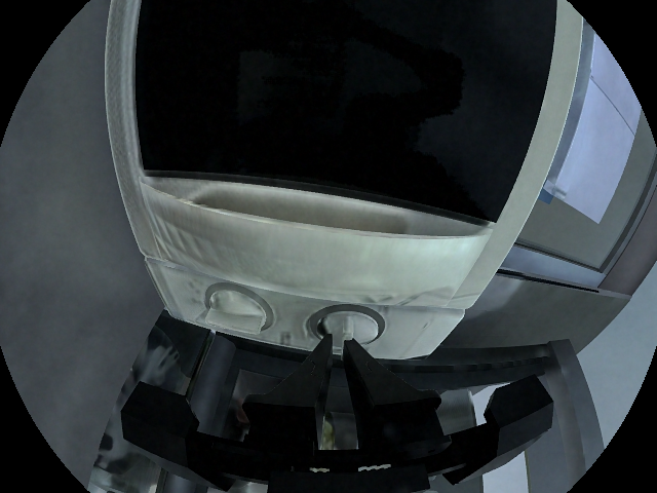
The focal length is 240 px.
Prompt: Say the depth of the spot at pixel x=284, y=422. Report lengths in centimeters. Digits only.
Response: 7.6

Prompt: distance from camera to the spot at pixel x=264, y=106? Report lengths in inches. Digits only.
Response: 3.0

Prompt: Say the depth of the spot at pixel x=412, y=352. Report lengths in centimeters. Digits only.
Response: 17.2

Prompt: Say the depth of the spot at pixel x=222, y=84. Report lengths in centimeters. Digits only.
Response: 6.9

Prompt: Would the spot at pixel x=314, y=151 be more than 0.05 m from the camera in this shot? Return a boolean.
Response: True

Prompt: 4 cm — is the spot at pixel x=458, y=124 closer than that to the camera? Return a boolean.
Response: False

